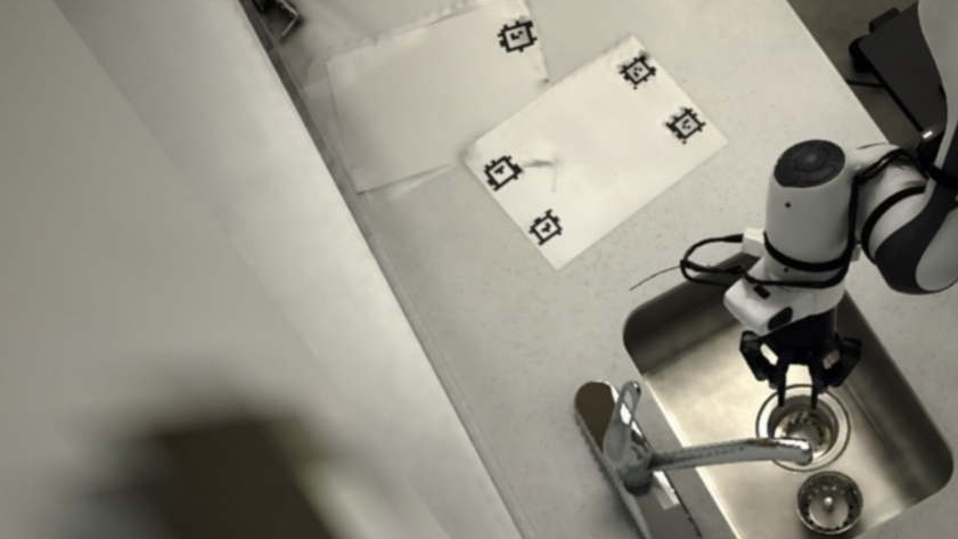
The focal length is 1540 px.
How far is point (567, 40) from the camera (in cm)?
203.5
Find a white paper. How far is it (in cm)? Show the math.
Pixel: (578, 136)
Edges: (506, 212), (677, 85)
Apparent size = sqrt((677 - 506)**2 + (212 - 85)**2) = 213 px
Actual size ~ 27.8 cm
Depth = focal length * actual size / apparent size = 1540 * 27.8 / 213 = 201.0 cm
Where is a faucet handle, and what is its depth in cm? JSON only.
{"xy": [637, 454], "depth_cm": 171.0}
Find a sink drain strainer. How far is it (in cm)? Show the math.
Pixel: (821, 512)
Edges: (805, 479), (852, 526)
Apparent size = sqrt((852 - 805)**2 + (526 - 479)**2) = 66 px
Actual size ~ 8.2 cm
Depth = focal length * actual size / apparent size = 1540 * 8.2 / 66 = 191.3 cm
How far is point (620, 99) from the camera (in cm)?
198.9
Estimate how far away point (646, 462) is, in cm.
173.5
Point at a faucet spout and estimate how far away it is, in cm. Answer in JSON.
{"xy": [726, 448], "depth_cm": 167.6}
